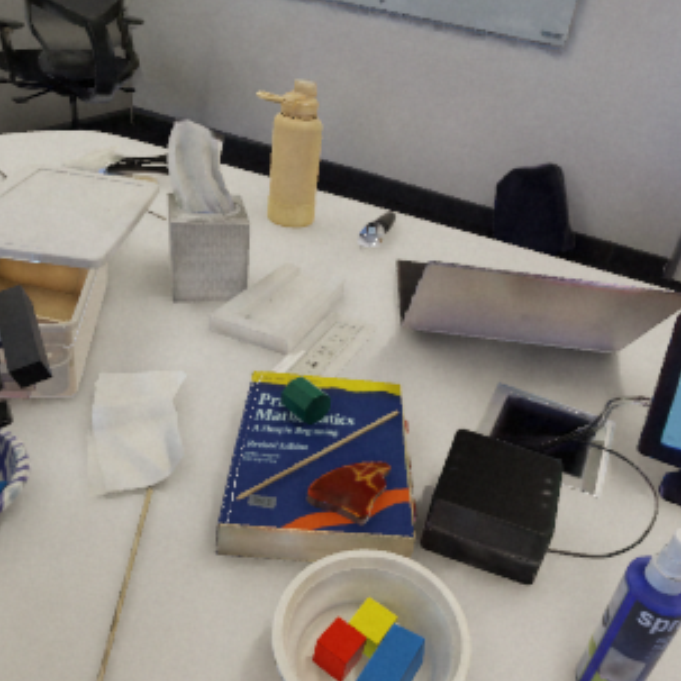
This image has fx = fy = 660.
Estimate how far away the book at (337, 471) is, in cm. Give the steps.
Actual span ≈ 18.3 cm
Opposite edges: (231, 461), (410, 478)
Apparent span = √((410 - 231)² + (478 - 461)²) = 180 px
Depth = focal length × actual span / apparent span = 660 × 18.3 / 180 = 67.1 cm
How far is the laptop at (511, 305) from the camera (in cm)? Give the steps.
Actual span ≈ 40.2 cm
Opposite edges: (398, 292), (660, 323)
Apparent span = √((660 - 398)² + (323 - 292)²) = 264 px
Depth = focal length × actual span / apparent span = 660 × 40.2 / 264 = 100.5 cm
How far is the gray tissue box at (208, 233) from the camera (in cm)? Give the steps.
Actual span ≈ 24.7 cm
Opposite edges: (205, 128), (210, 300)
Apparent span = √((210 - 205)² + (300 - 128)²) = 172 px
Depth = focal length × actual span / apparent span = 660 × 24.7 / 172 = 94.8 cm
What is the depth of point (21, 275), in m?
0.864
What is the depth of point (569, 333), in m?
0.980
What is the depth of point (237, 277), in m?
0.994
